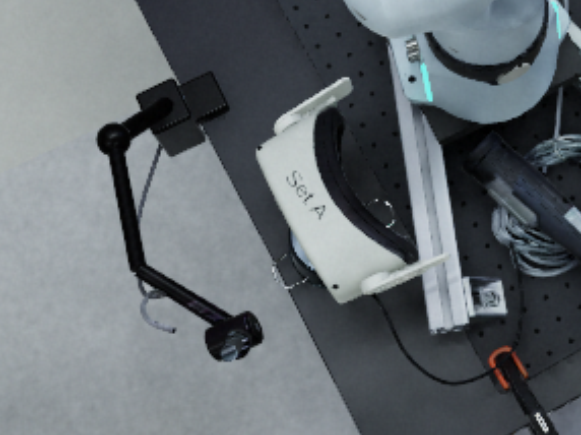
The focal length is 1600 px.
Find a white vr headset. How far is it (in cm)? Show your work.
Pixel: (319, 188)
Opposite edges: (294, 109), (395, 286)
Apparent size = √((395 - 294)² + (286 - 109)²) = 204 px
True size ≈ 20.3 cm
Depth = focal length · true size / apparent size = 1600 · 20.3 / 204 = 159.2 cm
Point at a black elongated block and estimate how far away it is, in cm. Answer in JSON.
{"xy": [537, 190], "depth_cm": 160.6}
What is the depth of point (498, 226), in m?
1.63
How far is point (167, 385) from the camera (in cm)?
232.1
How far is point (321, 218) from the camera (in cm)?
150.4
